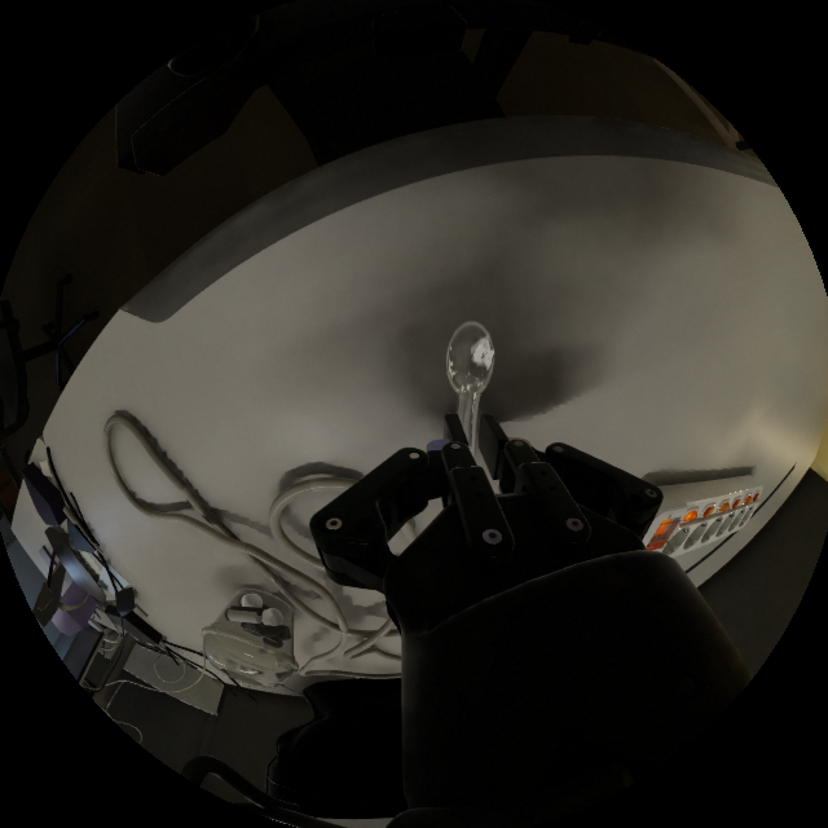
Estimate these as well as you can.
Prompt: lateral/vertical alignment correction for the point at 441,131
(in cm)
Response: Left 1.6 cm and up 17.6 cm.

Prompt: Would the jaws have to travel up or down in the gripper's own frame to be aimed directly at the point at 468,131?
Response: Up.

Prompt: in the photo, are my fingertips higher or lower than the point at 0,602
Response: Higher.

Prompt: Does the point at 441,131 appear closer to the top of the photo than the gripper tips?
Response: Yes.

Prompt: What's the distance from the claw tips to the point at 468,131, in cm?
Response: 17.7 cm.

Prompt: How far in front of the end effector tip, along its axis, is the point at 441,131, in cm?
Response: 0.7 cm.

